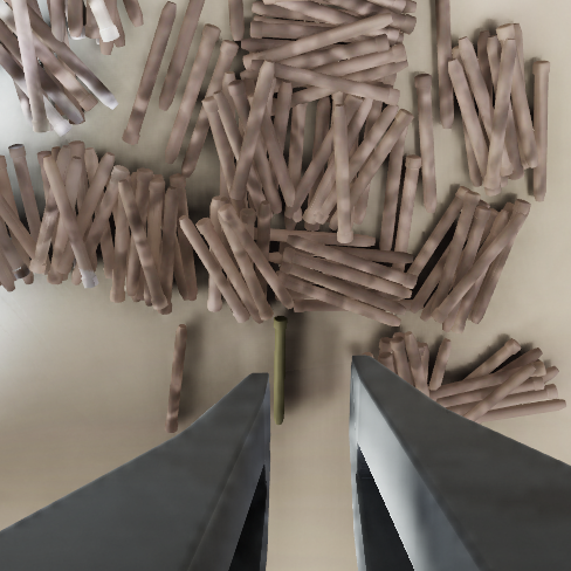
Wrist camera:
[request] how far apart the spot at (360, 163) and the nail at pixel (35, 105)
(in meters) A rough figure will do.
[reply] 0.04
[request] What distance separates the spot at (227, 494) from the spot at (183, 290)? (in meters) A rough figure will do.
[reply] 0.05
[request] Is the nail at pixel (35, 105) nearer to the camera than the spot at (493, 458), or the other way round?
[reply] spot at (493, 458)
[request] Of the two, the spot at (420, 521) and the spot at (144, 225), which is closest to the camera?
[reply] spot at (420, 521)
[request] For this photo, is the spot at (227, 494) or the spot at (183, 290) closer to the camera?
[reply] spot at (227, 494)
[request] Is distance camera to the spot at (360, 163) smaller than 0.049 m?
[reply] No
